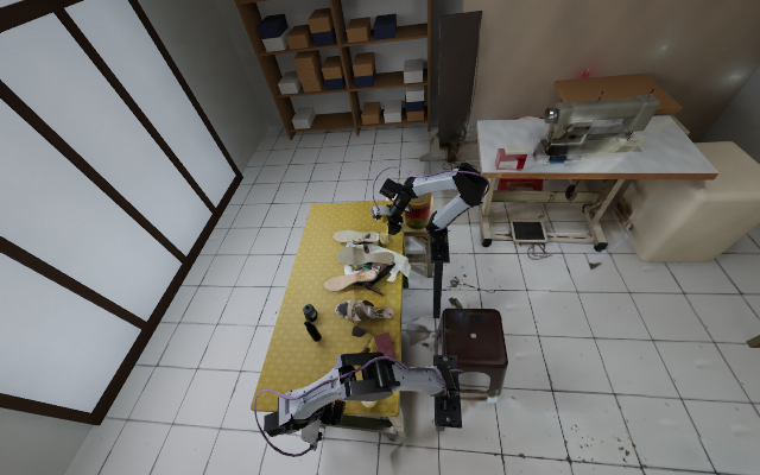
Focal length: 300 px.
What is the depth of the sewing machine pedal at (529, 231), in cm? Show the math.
Physical size ≈ 23.3 cm
Edges: (512, 231), (545, 231)
Size in pixels = 545 − 512 = 33 px
Depth = focal length × physical size / size in pixels = 300 × 23.3 / 33 = 211.8 cm
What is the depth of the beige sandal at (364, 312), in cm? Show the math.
Physical size ≈ 23.0 cm
Edges: (336, 312), (393, 312)
Size in pixels = 393 − 336 = 57 px
Depth = focal length × physical size / size in pixels = 300 × 23.0 / 57 = 121.1 cm
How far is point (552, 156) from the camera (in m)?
1.68
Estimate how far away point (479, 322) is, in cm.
140.7
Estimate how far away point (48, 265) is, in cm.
152.5
